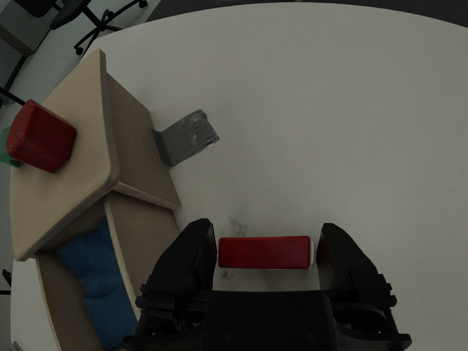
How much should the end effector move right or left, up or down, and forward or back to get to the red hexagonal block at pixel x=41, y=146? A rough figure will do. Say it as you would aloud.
left by fourteen centimetres, up by five centimetres and forward by two centimetres
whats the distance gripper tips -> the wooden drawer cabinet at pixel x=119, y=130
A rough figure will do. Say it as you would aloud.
fifteen centimetres
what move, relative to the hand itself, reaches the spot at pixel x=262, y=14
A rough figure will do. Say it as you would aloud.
left by zero centimetres, up by fourteen centimetres and forward by twenty-five centimetres
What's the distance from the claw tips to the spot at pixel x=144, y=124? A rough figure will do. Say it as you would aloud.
nineteen centimetres
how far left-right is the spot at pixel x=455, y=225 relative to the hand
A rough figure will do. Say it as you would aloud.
right by sixteen centimetres
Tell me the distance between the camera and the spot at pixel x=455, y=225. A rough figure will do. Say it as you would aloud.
seventeen centimetres
